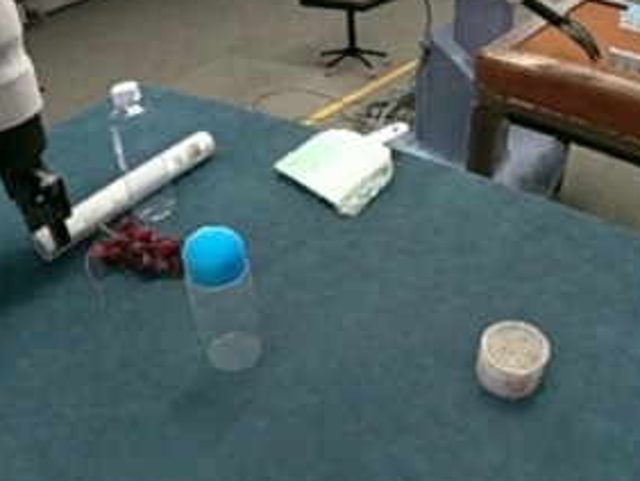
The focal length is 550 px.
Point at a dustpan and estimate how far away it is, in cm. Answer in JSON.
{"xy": [352, 166], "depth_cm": 70.4}
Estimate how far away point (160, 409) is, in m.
0.47
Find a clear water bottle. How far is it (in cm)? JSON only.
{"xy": [128, 141], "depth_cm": 62.3}
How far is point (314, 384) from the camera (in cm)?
47.2
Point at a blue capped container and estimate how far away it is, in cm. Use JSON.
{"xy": [239, 348], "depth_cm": 47.4}
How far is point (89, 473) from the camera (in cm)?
41.8
